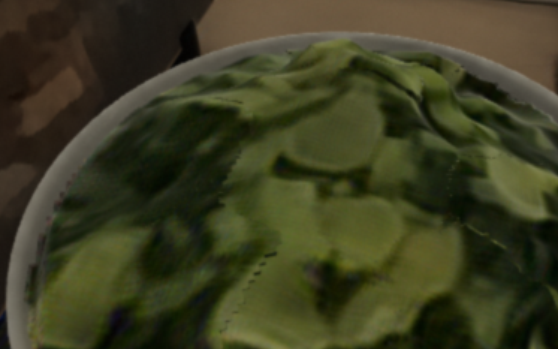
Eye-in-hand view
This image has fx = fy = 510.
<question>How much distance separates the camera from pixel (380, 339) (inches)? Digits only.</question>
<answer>3.6</answer>
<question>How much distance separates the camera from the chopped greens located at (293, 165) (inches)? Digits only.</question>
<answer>4.2</answer>
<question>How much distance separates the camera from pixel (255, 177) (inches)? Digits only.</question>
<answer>4.2</answer>
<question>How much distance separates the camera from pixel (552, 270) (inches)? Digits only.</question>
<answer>3.7</answer>
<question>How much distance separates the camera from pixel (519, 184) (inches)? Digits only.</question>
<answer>4.3</answer>
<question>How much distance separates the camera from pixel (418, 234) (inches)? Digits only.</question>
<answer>3.9</answer>
